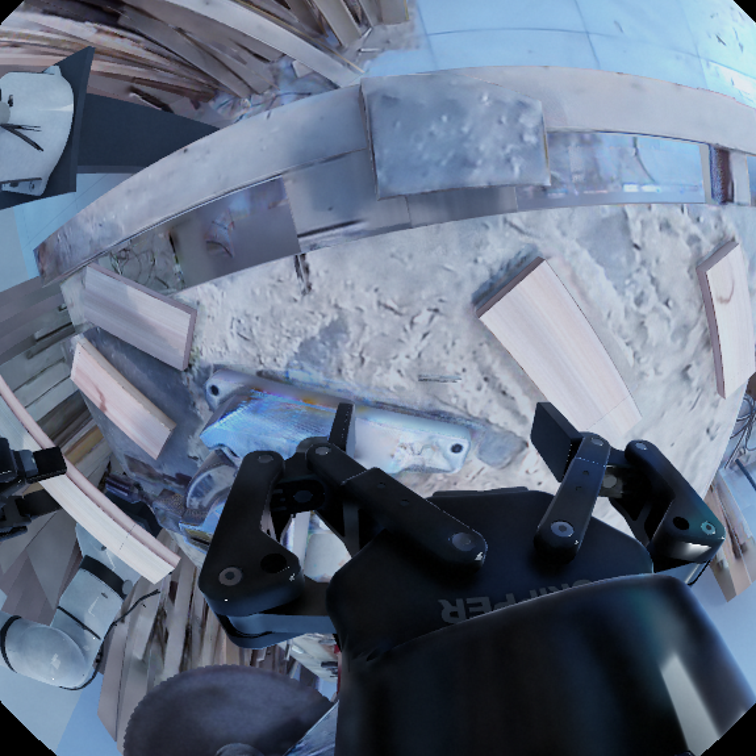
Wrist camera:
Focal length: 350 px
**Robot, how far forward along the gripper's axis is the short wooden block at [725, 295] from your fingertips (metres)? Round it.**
0.12 metres

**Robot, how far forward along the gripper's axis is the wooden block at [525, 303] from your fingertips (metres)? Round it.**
0.12 metres

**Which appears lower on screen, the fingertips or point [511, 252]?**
the fingertips

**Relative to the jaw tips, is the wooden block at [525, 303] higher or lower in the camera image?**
higher

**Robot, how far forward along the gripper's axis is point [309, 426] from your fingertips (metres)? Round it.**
0.12 metres

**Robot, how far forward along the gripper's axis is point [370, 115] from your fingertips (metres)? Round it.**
0.09 metres

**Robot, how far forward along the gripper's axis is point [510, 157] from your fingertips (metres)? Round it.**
0.10 metres

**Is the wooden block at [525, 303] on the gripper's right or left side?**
right

